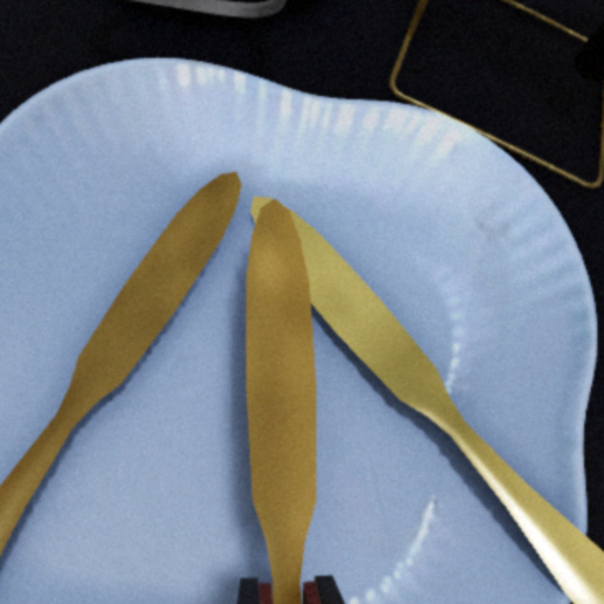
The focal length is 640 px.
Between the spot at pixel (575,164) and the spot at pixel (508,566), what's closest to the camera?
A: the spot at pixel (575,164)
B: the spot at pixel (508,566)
B
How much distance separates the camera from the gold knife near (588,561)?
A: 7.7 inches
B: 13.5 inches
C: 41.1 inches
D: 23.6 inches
A
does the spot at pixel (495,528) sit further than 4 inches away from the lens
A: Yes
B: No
A
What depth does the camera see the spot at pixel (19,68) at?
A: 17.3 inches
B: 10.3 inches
B
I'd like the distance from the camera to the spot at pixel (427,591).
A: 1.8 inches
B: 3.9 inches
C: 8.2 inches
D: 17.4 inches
C
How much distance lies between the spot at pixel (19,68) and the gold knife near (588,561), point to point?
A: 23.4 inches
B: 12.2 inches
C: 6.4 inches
B
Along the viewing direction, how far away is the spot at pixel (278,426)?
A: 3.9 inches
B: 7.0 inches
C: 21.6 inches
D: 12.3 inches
B
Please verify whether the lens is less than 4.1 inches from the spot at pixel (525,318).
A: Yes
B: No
B
